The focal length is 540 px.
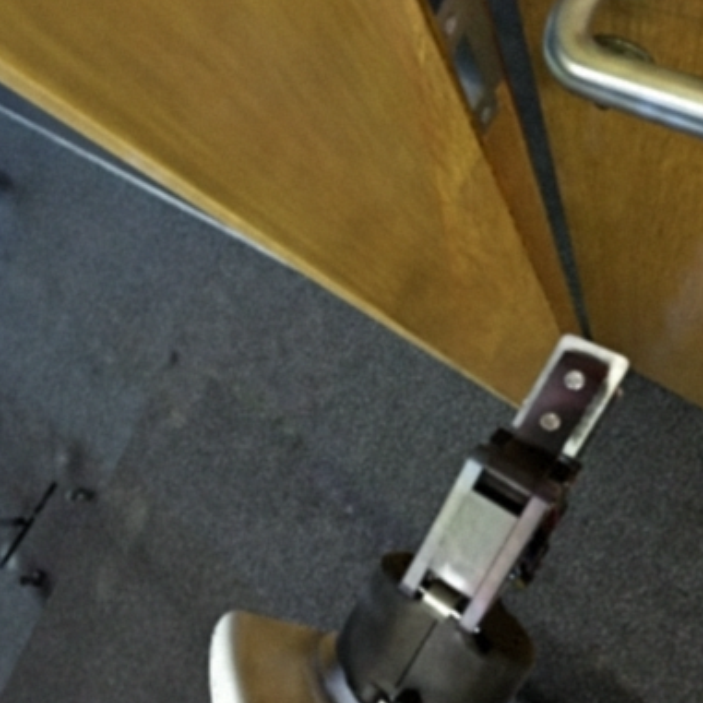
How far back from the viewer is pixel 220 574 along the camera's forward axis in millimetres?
1432

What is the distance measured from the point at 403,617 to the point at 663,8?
29.1 cm

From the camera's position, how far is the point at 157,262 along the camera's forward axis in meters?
1.777

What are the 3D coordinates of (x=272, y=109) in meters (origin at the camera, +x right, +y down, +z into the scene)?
(-0.033, -0.087, 0.211)

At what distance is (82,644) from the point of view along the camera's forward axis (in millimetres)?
1595

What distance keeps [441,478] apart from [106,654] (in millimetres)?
1227

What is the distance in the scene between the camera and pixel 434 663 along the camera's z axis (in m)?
0.196

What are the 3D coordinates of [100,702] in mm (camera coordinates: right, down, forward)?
(-806, 1116, 1518)

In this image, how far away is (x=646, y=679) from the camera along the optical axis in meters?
1.002

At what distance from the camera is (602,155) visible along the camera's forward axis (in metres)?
0.431

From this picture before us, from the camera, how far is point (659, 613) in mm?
1020

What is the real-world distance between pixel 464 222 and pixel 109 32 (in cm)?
27.0

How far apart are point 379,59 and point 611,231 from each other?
0.380m

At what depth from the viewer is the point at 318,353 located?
1.447 metres

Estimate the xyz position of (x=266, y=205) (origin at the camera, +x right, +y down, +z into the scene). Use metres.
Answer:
(-0.038, -0.057, 0.230)

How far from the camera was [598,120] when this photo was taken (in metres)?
0.392
